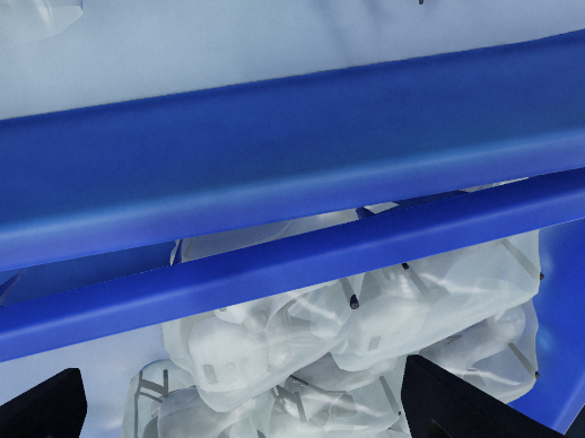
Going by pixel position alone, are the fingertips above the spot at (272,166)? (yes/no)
No.
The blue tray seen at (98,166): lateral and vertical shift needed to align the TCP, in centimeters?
Roughly 5.5 cm to the left and 4.2 cm up.
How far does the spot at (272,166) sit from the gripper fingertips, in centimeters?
6.9 cm.
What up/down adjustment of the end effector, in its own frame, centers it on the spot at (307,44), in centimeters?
For the arm to point straight at the spot at (307,44), its up/down shift in the tool frame is 8.8 cm up.
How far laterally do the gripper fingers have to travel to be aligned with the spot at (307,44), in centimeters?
It's 2.7 cm to the right.
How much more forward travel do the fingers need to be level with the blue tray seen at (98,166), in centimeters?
The blue tray seen at (98,166) is 6.1 cm ahead.
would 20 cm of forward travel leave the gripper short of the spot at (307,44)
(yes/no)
no
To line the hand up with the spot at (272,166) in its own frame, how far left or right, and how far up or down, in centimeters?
In the gripper's frame, pointing the fingers straight at the spot at (272,166) calls for a shift of 0.9 cm to the right and 4.4 cm up.
